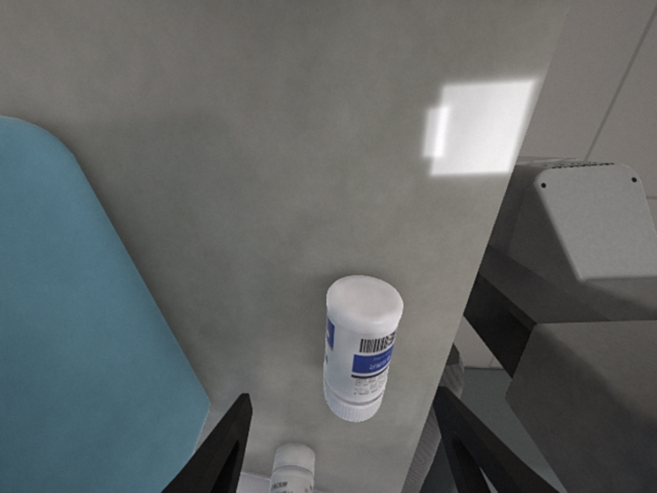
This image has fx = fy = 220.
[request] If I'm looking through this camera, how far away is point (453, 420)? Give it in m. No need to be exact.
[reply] Roughly 0.08 m
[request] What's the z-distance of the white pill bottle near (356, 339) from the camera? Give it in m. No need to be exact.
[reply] Roughly 0.12 m
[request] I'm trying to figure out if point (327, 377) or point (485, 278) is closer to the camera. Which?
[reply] Point (327, 377)
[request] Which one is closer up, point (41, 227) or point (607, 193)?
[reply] Point (41, 227)
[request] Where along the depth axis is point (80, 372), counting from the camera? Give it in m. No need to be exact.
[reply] Roughly 0.11 m
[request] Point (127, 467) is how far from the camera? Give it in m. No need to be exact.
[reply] Roughly 0.12 m
